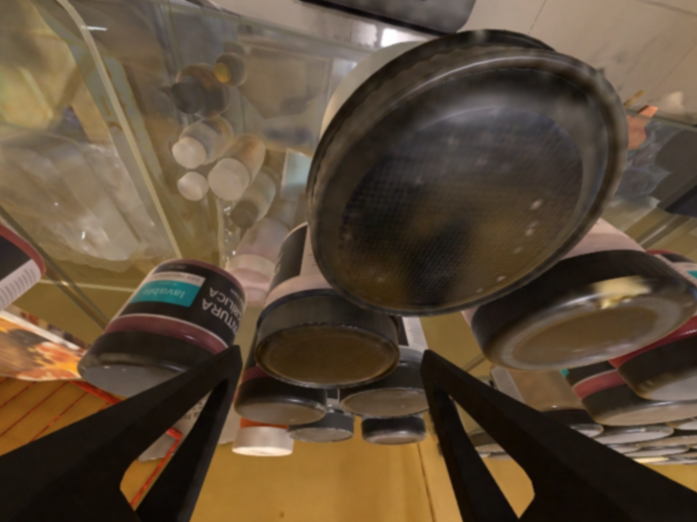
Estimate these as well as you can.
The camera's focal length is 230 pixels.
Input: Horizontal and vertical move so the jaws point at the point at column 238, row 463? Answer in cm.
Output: left 13.0, down 27.4
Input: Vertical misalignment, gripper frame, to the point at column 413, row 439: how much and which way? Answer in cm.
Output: down 17.3
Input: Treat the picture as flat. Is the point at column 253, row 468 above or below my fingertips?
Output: below
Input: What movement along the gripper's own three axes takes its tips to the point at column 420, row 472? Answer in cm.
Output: right 12.6, down 31.6, forward 10.4
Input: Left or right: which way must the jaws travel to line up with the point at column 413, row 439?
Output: right
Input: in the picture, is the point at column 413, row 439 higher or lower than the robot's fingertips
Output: lower
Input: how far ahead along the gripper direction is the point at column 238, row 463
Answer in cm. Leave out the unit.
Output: 9.3
